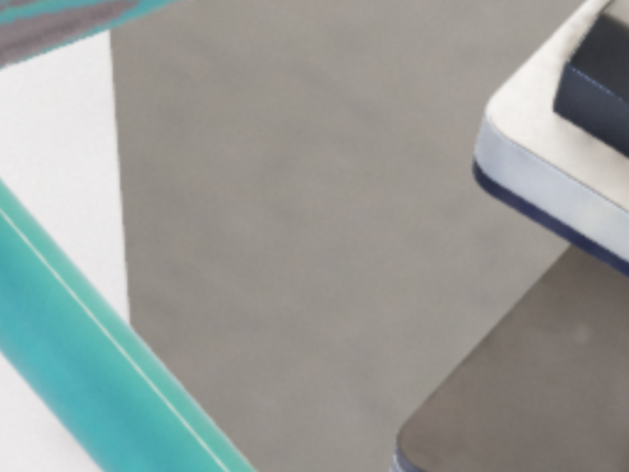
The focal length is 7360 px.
Question: Which is at less depth: the spot at 96,189 or the spot at 145,436?
Answer: the spot at 145,436

Question: From where this photo was taken, how far away is the spot at 502,419, in m? Round it.
Answer: approximately 0.60 metres

Question: Where along the depth axis is the spot at 615,343, counting from the camera, in m? Round it.
Answer: approximately 0.61 metres

Question: Find the real distance, not the image one, between the spot at 615,343 and the spot at 478,443. Answer in m. Round it.
Answer: approximately 0.02 metres

Question: what's the real distance the spot at 502,419 to the spot at 145,436
Answer in m. Round it.
Answer: approximately 0.04 metres

Question: If I'm looking through this camera, how far away is the spot at 478,443, in m? Round it.
Answer: approximately 0.60 metres

Question: Is the spot at 515,458 in excess of 1.4 metres from the lens? Reply YES or NO.
Answer: NO

Question: How long would a straight line from the spot at 515,458 to the spot at 96,189 be, in m? Round it.
Answer: approximately 0.89 metres

